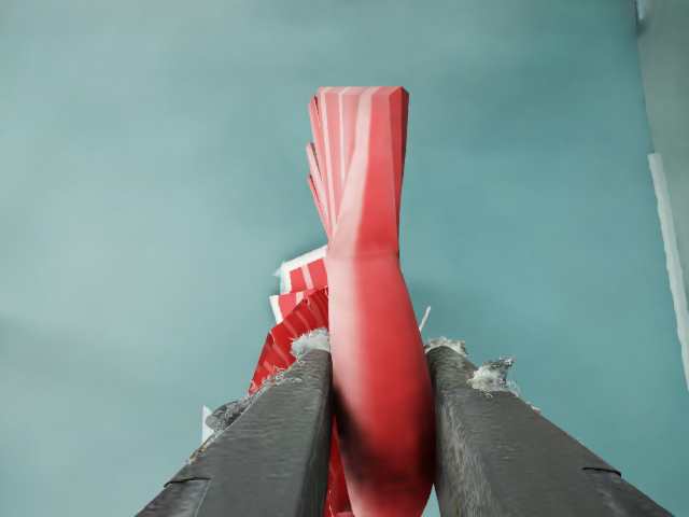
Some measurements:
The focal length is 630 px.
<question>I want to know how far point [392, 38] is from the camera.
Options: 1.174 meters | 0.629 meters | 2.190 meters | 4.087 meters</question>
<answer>0.629 meters</answer>
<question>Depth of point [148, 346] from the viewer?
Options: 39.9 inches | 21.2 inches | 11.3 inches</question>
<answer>21.2 inches</answer>
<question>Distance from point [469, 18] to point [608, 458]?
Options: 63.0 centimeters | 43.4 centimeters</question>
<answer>43.4 centimeters</answer>
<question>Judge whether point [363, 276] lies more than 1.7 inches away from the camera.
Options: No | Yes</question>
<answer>Yes</answer>
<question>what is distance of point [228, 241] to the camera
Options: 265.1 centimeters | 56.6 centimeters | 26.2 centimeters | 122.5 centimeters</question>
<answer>56.6 centimeters</answer>
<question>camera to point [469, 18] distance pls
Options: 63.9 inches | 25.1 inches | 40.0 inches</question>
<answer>25.1 inches</answer>
